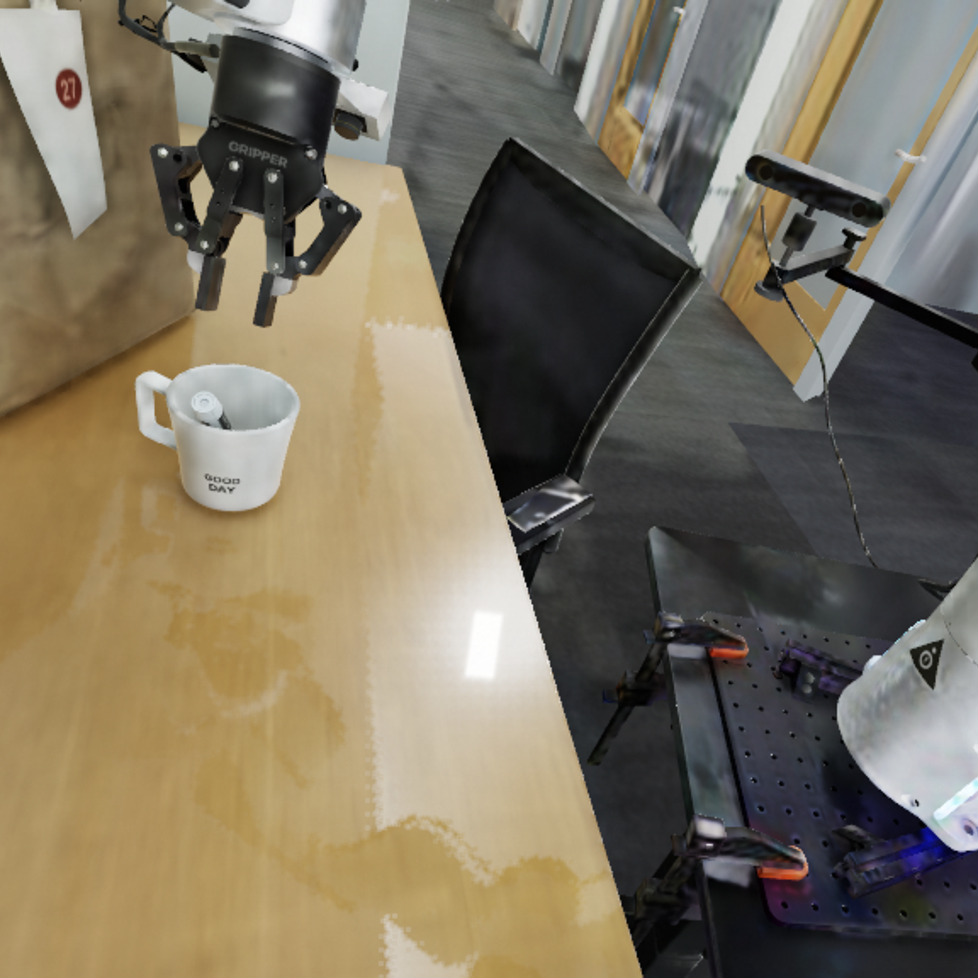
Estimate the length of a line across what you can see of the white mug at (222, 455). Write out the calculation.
Actual size ≈ 11.8 cm
Endpoints: (214, 365), (228, 510)
Apparent size = √((228 - 214)² + (510 - 365)²) = 146 px
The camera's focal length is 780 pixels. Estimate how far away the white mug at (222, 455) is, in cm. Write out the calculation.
Distance = focal length · actual size / apparent size = 780 · 11.8 / 146 = 63.0 cm
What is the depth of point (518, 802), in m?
0.518
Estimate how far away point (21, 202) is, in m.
0.596
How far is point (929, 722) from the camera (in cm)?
60.4
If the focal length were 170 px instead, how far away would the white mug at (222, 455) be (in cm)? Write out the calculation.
Distance = focal length · actual size / apparent size = 170 · 11.8 / 146 = 13.7 cm
